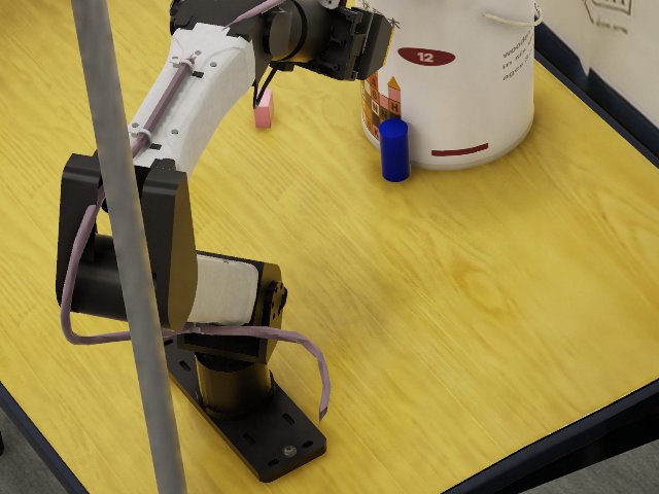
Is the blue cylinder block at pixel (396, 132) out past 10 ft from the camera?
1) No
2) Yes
1
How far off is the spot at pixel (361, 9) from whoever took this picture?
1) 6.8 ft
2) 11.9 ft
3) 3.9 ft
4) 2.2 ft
1
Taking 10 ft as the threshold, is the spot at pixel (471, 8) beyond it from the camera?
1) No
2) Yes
1
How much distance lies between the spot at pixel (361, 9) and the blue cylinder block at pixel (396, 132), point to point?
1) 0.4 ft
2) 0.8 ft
2
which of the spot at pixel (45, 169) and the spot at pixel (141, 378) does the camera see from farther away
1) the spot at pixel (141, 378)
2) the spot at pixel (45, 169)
2
